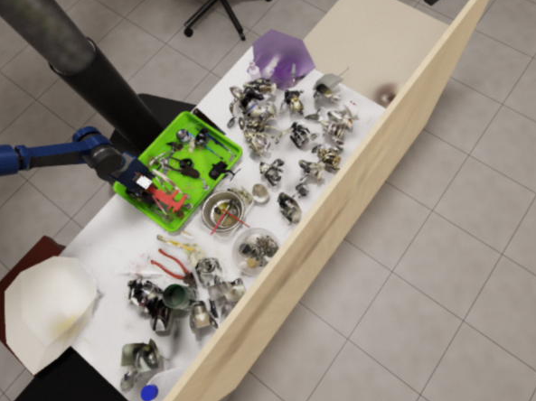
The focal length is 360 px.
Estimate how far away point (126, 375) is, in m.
1.036
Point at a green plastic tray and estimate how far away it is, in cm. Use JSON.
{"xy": [179, 181], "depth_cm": 125.8}
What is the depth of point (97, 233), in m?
1.219
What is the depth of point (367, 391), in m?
1.678
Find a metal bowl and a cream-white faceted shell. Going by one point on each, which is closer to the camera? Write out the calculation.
Metal bowl: at (207, 210), depth ≈ 120.1 cm
Cream-white faceted shell: at (36, 337), depth ≈ 106.2 cm
Comparison: 106.2 < 120.1
Answer: cream-white faceted shell
